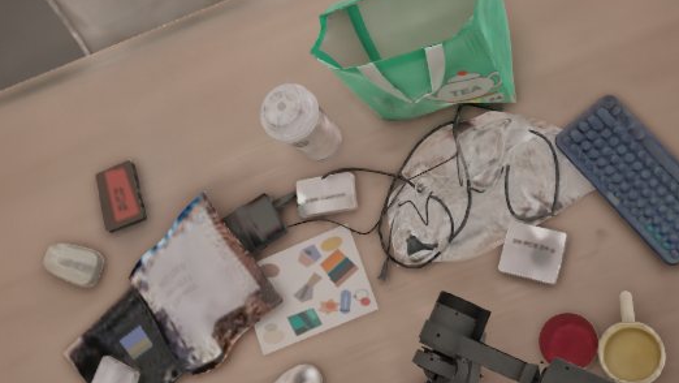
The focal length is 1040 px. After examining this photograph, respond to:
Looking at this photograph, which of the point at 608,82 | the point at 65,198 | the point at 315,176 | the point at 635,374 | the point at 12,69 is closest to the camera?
the point at 635,374

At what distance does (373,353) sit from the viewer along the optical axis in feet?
5.540

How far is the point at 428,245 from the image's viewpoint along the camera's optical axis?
167.7cm

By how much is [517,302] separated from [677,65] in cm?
45.3

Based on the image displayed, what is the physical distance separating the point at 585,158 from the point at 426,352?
0.486m

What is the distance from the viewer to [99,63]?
1.956 meters

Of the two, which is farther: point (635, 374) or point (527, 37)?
point (527, 37)

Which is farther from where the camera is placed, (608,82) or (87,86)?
(87,86)

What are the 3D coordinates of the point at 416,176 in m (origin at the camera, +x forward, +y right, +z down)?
(1.710, 0.127, -0.025)

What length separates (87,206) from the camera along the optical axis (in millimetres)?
1897

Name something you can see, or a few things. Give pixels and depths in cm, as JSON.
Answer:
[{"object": "cream mug", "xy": [627, 345], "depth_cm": 157.4}, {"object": "food pouch", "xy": [208, 301], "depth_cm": 177.5}, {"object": "small white square box", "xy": [540, 246], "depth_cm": 163.1}, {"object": "green tote bag", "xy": [380, 33], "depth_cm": 173.6}, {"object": "sticker sheet", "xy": [329, 261], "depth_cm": 174.1}]

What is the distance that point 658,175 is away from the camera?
63.36 inches

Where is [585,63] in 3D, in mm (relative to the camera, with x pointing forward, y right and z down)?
(1691, 401, -208)

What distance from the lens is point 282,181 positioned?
1798 millimetres

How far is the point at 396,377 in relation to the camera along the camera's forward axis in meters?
1.670

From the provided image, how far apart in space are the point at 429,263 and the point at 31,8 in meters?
1.741

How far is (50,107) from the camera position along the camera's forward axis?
6.451 feet

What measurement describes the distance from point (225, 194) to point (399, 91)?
41.0 centimetres
